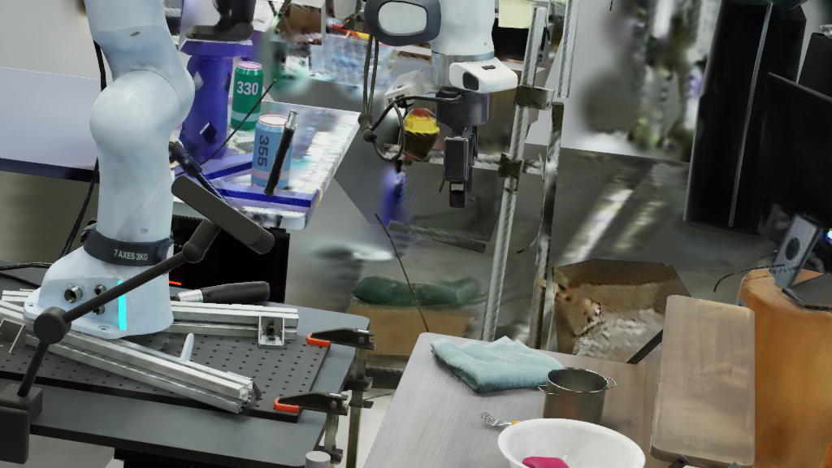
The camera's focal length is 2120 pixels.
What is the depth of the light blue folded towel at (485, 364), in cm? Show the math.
True size ≈ 19.2 cm
Opposite edges: (443, 364), (561, 364)
Size in pixels = 561 - 443 = 118 px
Depth = focal length × true size / size in pixels = 2120 × 19.2 / 118 = 344.9 cm
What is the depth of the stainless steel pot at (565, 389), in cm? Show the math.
True size ≈ 10.3 cm
Opposite edges: (541, 390), (605, 398)
Size in pixels = √((605 - 541)² + (398 - 390)²) = 64 px
Depth = focal length × true size / size in pixels = 2120 × 10.3 / 64 = 341.2 cm
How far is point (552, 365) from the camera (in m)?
3.394
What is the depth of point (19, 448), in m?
2.947
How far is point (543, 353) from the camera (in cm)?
351.4
